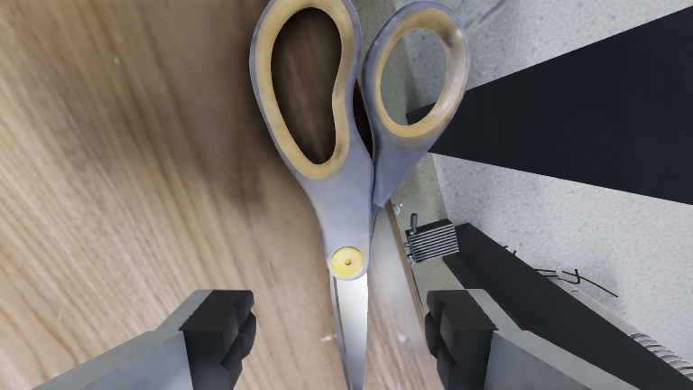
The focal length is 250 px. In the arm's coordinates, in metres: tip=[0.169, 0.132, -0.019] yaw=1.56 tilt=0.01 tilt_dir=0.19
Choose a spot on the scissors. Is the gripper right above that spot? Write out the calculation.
Scissors: at (348, 222)
Where the gripper would land: (342, 253)
Error right in the picture ≈ 0.003 m
Error up in the picture ≈ 0.013 m
Picture right, in the arm's axes = (cos(yaw), sin(yaw)) = (cos(1.56), sin(1.56)) = (0.011, 1.000)
Picture up, in the arm's axes = (-sin(yaw), cos(yaw)) = (-1.000, 0.011)
Move = error right × picture right + error up × picture up = 0.003 × (0.011, 1.000) + 0.013 × (-1.000, 0.011) = (-0.013, 0.003) m
Goal = tip + move = (0.169, 0.132) + (-0.013, 0.003) = (0.156, 0.135) m
Distance to move = √((-0.013)² + 0.003²) = 0.013 m
Lined up (within 0.02 m)? 0.013 < 0.02, so yes
